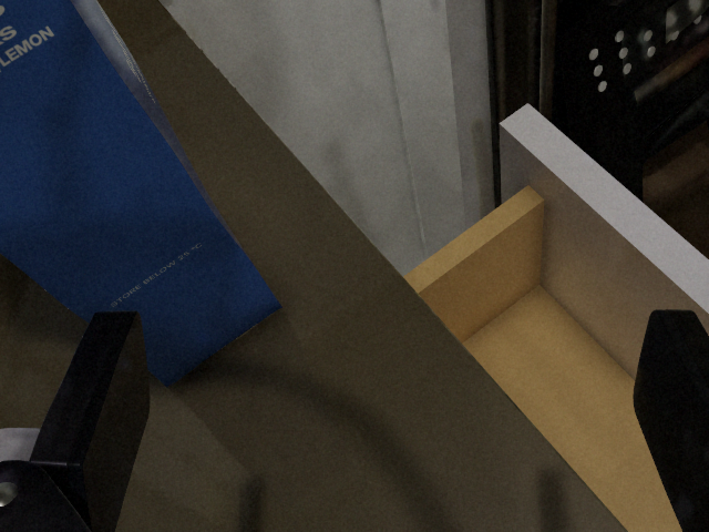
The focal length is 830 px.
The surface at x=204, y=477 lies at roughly 307 mm from the camera.
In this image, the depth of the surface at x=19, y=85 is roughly 194 mm.
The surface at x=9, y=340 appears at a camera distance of 349 mm.
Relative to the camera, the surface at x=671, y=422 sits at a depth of 131 mm.
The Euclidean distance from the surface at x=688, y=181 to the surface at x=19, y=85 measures 1320 mm.
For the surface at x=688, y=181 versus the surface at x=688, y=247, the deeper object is the surface at x=688, y=181.
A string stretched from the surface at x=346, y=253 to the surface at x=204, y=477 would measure 104 mm.
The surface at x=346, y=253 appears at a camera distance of 341 mm.
